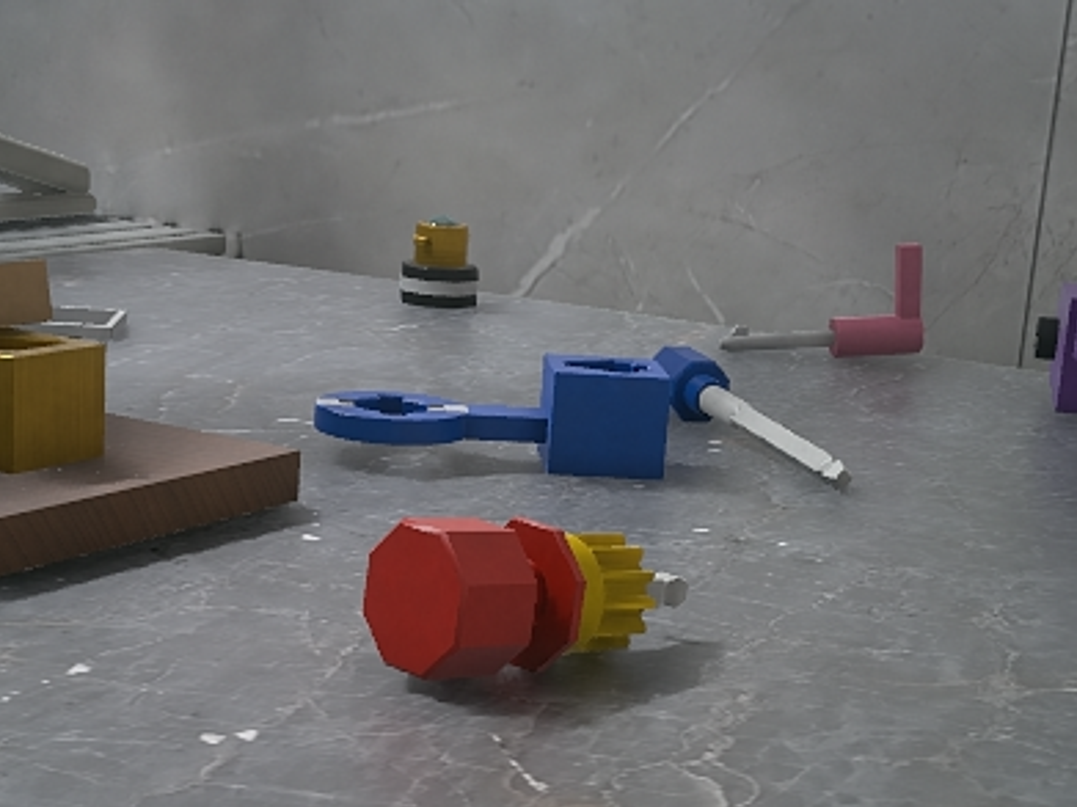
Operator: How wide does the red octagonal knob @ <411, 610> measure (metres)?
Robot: ~0.033 meters
